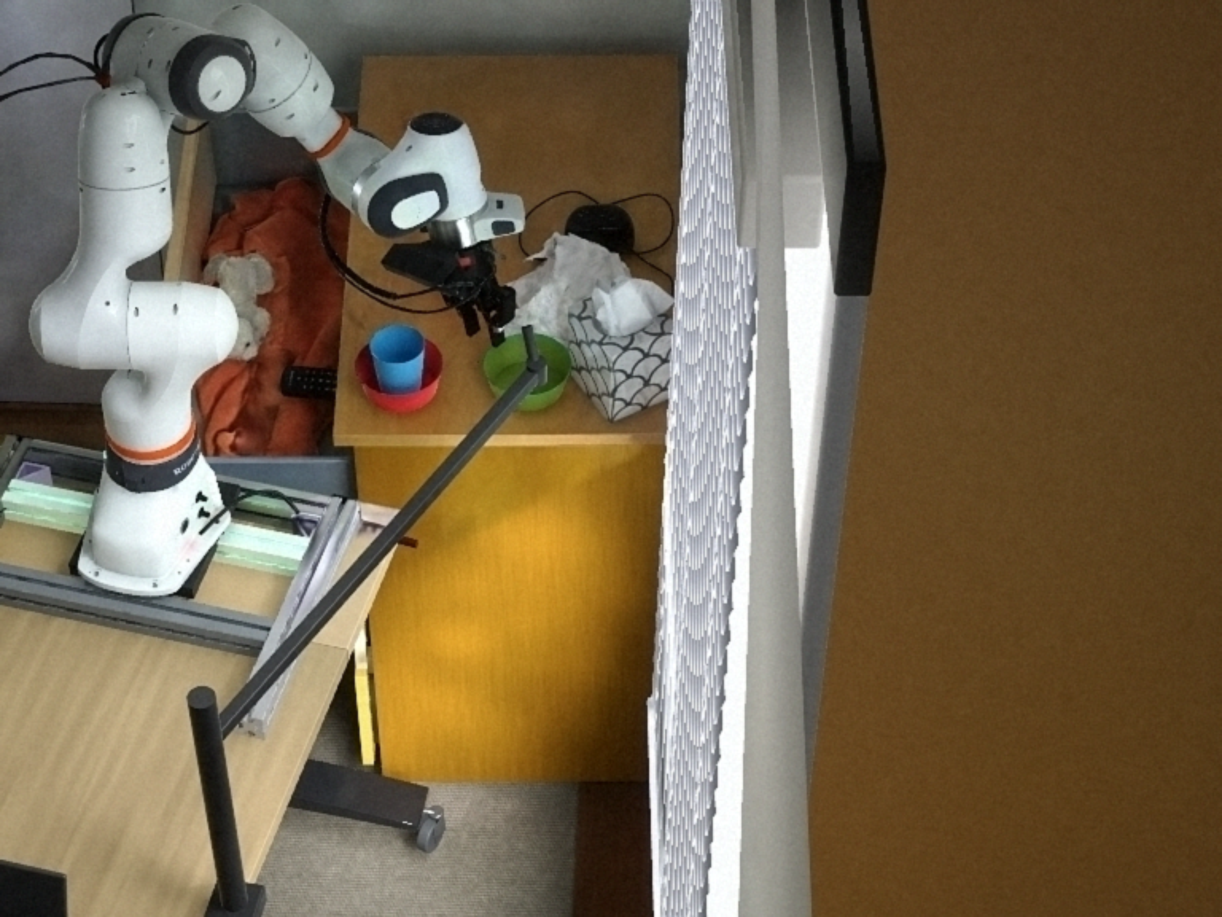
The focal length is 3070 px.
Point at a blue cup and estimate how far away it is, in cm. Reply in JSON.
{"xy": [404, 368], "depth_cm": 416.3}
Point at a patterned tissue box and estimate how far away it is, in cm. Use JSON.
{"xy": [621, 384], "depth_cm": 414.8}
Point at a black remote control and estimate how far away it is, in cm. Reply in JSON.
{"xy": [319, 378], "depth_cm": 452.0}
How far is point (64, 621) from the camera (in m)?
3.99
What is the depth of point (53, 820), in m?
3.77
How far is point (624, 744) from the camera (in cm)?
463.8
